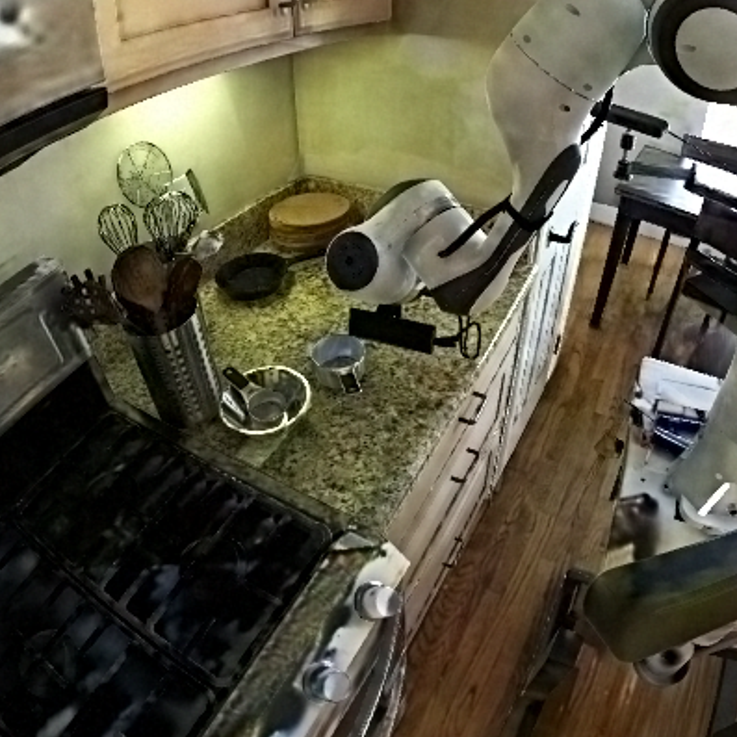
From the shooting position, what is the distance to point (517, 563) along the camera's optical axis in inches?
61.42

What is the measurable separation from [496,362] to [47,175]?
3.083ft

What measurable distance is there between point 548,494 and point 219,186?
141.2 cm

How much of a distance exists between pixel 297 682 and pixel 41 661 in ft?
1.04

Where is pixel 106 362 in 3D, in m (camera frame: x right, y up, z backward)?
(-0.501, 0.016, -0.953)

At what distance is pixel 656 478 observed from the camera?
2.317 feet

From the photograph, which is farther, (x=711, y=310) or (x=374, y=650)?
(x=711, y=310)

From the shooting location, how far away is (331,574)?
0.60 meters

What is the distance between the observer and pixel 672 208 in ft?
6.10

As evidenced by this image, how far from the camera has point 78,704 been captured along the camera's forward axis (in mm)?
484

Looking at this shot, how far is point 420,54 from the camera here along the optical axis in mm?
974

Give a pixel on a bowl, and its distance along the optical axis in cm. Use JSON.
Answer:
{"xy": [231, 407], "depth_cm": 79.7}

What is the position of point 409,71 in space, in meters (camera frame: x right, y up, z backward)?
(0.071, 0.621, -1.009)

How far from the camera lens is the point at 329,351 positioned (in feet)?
2.98

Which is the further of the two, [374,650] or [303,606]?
[374,650]

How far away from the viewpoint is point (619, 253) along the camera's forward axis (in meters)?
2.17

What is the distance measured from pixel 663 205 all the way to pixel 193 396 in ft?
6.36

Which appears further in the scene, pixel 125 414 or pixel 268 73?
pixel 268 73
